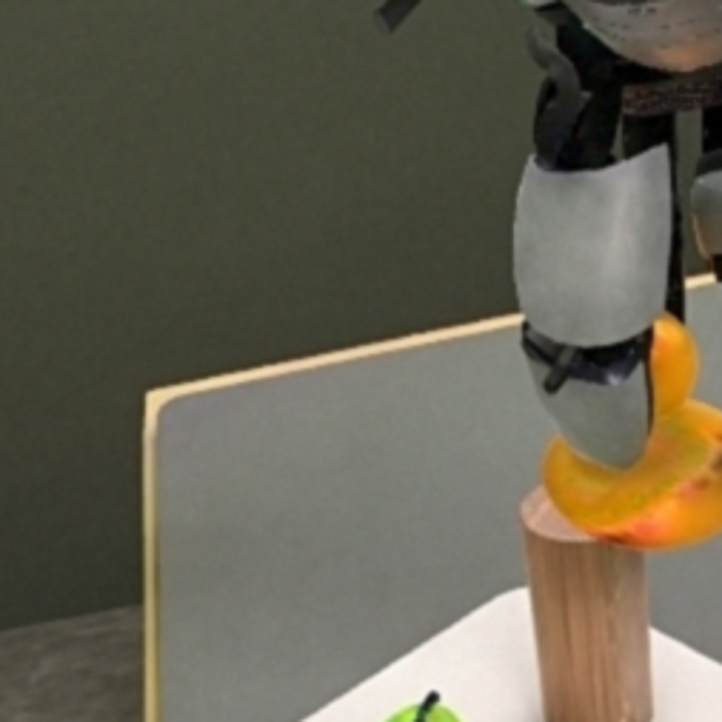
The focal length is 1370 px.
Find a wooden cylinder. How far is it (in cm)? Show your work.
Position in the image: (583, 669)
Edges: (530, 621), (647, 608)
Apparent size = sqrt((647 - 530)^2 + (621 - 608)^2) = 118 px
Real size: about 4.4 cm
Distance = focal length * real size / apparent size = 1370 * 4.4 / 118 = 51.1 cm
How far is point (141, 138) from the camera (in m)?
1.86
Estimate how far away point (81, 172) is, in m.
1.86
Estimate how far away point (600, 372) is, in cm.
36.5
